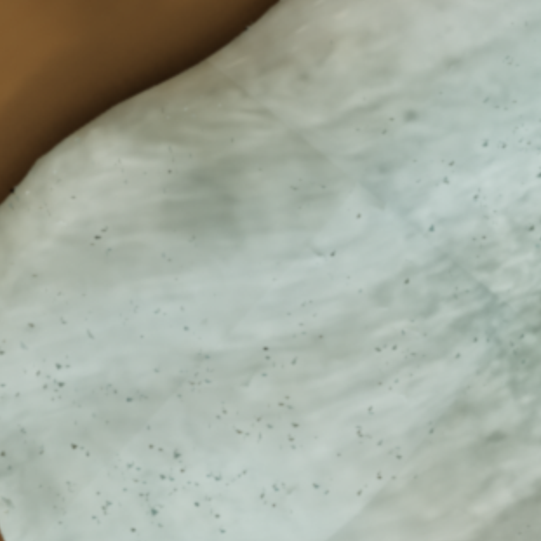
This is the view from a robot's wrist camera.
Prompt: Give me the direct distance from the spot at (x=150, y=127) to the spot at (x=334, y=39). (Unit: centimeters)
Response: 3.3 centimetres

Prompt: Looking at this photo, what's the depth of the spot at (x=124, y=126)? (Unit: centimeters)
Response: 18.6 centimetres

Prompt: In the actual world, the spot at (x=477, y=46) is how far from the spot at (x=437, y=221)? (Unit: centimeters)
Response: 3.1 centimetres

